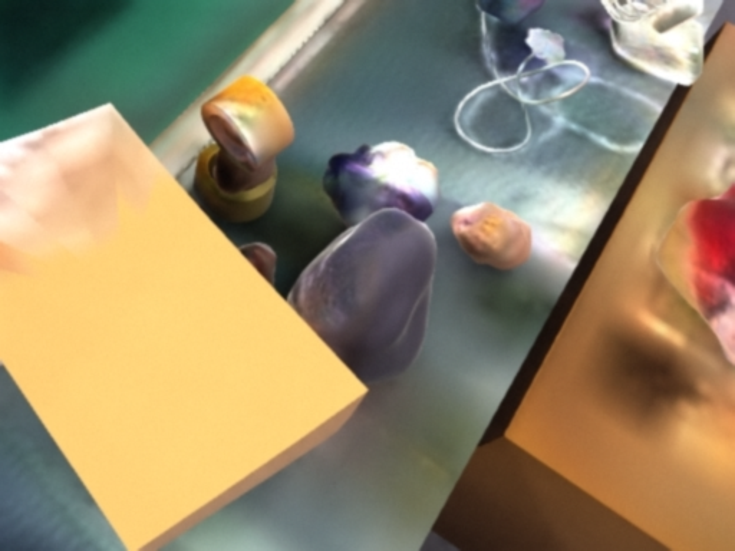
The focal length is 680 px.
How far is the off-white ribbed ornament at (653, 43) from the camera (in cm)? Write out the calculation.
Actual span ≈ 12.7 cm
Opposite edges: (608, 43), (703, 43)
Span in pixels = 703 − 608 = 95 px
Distance from the camera = focal length × actual span / span in pixels = 680 × 12.7 / 95 = 90.9 cm
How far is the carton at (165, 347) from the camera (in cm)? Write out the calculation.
Actual span ≈ 24.2 cm
Opposite edges: (22, 134), (257, 484)
Span in pixels = √((257 − 22)² + (484 − 134)²) = 422 px
Distance from the camera = focal length × actual span / span in pixels = 680 × 24.2 / 422 = 39.0 cm
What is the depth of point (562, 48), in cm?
87.4
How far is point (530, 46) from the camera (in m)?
0.875
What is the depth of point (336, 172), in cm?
70.5
